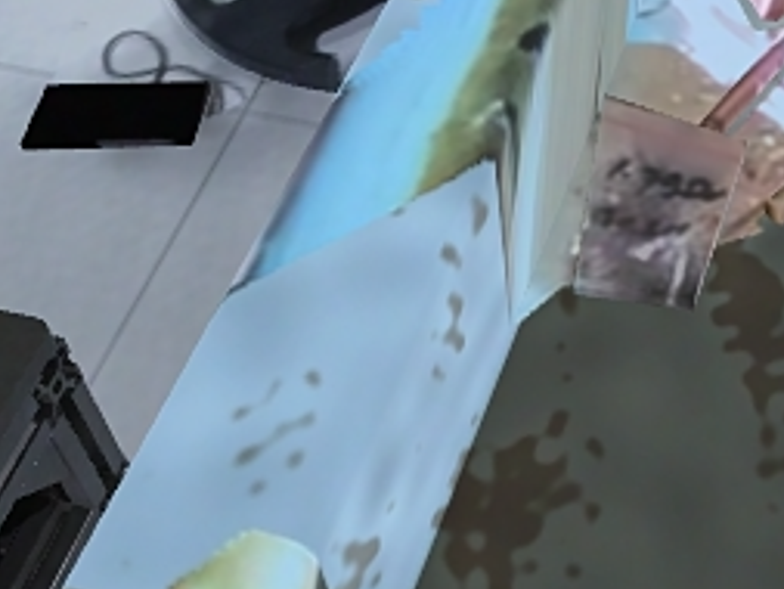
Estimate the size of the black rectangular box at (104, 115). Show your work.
Real size: about 14.7 cm
Edges: (31, 118), (204, 112)
Size in the image = sqrt((204 - 31)^2 + (118 - 112)^2) = 173 px
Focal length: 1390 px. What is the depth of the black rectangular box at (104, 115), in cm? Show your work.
Distance from the camera = focal length * real size / size in the image = 1390 * 14.7 / 173 = 118.1 cm
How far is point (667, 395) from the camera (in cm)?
25.7
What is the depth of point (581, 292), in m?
0.271
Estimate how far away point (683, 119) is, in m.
0.299
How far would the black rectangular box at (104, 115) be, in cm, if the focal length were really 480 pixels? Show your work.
Distance from the camera = focal length * real size / size in the image = 480 * 14.7 / 173 = 40.8 cm
